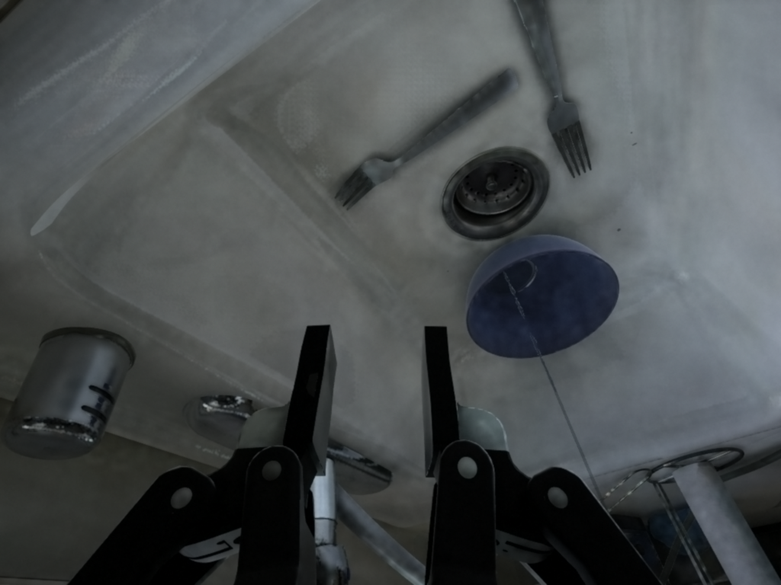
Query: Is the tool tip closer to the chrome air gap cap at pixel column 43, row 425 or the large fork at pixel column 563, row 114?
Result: The closer one is the chrome air gap cap.
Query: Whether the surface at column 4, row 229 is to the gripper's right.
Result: Nope.
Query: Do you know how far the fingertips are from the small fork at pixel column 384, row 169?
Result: approx 28.2 centimeters
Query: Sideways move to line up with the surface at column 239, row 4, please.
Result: Should be 3.8 centimeters left.
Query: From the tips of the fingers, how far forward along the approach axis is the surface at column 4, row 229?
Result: 5.4 centimeters along the approach axis.
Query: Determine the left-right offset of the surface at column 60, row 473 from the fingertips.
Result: Maybe 22.8 centimeters left.
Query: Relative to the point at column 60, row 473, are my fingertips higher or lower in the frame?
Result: The fingertips are higher in the frame.
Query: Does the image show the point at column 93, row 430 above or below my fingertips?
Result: In the image, the point at column 93, row 430 is below the fingertips.
